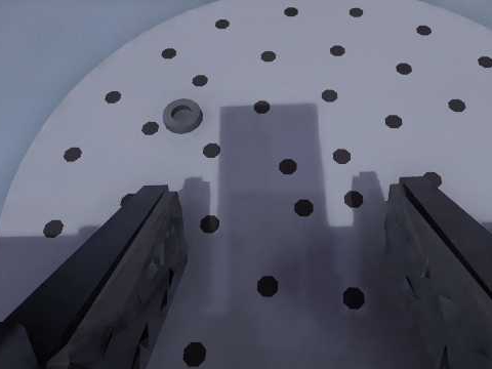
| pixel [4, 167] z distance from camera | 4.4 inches |
| fingertips to pixel [276, 286] | 1.0 inches |
| pixel [396, 46] left or right of hand | right |
| required lateral move for pixel [4, 167] | left |
| pixel [396, 46] forward offset from the jaw tips along the approach axis | 2.7 inches |
